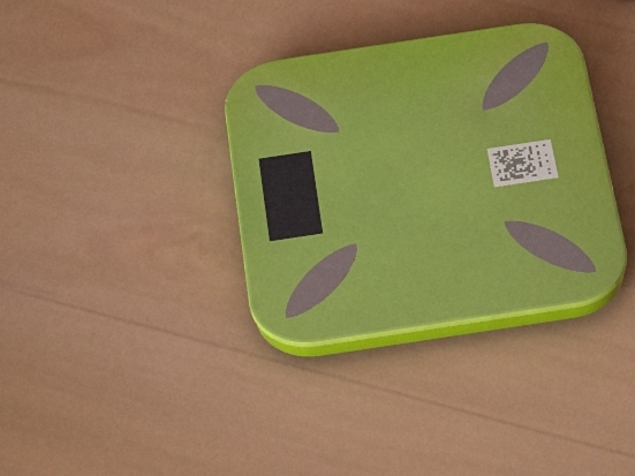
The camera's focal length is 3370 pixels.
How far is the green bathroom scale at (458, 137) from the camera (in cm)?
228.6
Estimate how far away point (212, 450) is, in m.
2.200
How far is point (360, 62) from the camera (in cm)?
237.1
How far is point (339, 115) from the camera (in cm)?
234.1
